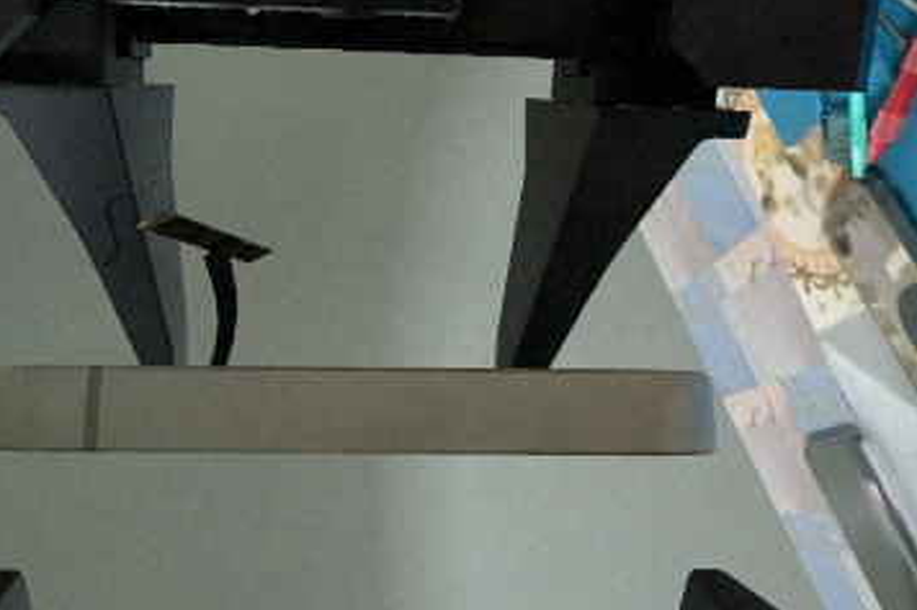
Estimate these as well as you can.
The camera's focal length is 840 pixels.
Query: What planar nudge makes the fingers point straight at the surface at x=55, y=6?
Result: I'd say 53 mm to the left and 60 mm up.
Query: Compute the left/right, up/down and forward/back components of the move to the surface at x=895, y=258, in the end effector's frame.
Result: In the end effector's own frame, reaching the surface at x=895, y=258 takes a move of 259 mm to the right, 99 mm down and 269 mm forward.
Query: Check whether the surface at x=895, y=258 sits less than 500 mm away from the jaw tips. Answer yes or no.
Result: yes
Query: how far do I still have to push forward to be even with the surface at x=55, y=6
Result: Something like 75 mm.
